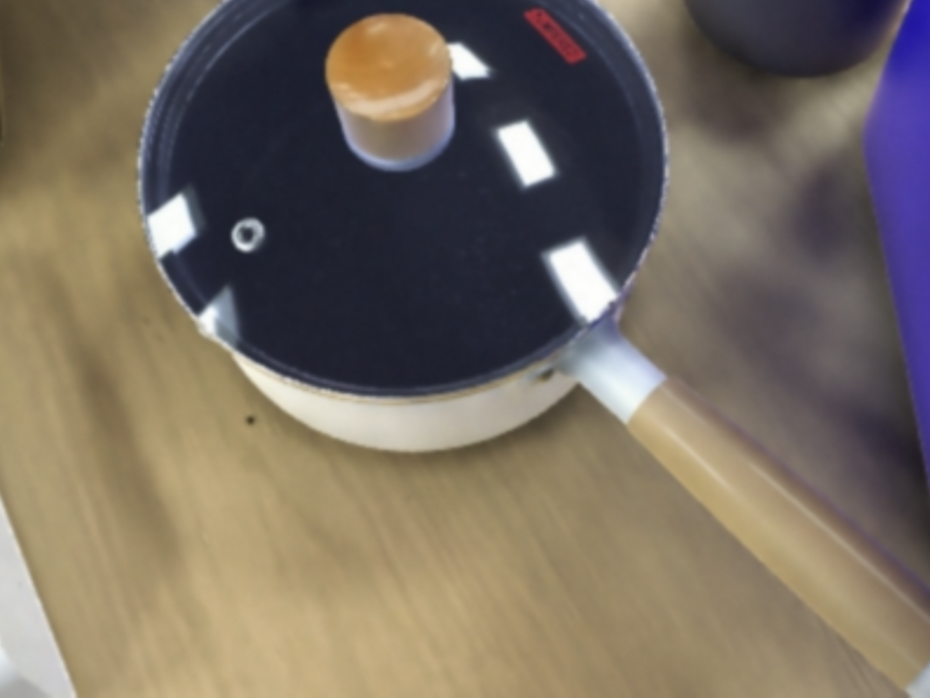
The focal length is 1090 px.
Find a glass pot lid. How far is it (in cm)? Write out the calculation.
Position in the image: (338, 137)
Edges: (135, 169), (667, 169)
Apparent size = 667 - 135 = 532 px
Physical size ≈ 17.0 cm
Depth = focal length · physical size / apparent size = 1090 · 17.0 / 532 = 34.8 cm
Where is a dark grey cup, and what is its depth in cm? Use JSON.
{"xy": [832, 26], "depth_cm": 42.4}
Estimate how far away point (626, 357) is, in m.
0.33
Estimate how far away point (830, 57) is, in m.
0.44
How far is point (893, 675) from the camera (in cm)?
28.4
